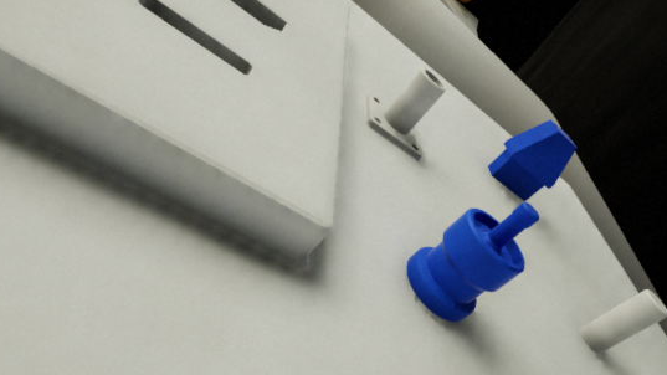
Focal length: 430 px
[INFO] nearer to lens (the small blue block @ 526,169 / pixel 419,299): Pixel 419,299
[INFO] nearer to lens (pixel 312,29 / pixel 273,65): Pixel 273,65
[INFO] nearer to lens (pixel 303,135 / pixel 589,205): Pixel 303,135
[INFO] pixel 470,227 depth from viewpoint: 6.5 centimetres
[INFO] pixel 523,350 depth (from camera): 7.8 centimetres
